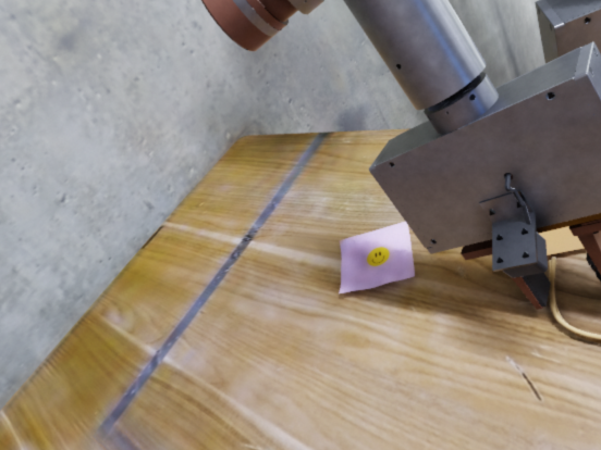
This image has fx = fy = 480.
what depth is point (421, 7) at

Roughly 10.3 in.

what depth is the light purple paper note at (385, 262) at

Roughly 18.8 in.

what depth is point (83, 3) at

Roughly 26.2 in.

what depth is point (314, 214) at

Roughly 23.4 in.

what depth is point (164, 30) at

Roughly 29.5 in.

what depth is point (159, 236) at

Roughly 30.1 in.

From the camera's point of view, is point (61, 348) or point (113, 447) farther away?

Point (61, 348).

dist point (61, 348) to the light purple paper note at (385, 262)?

Roughly 19.5 in.

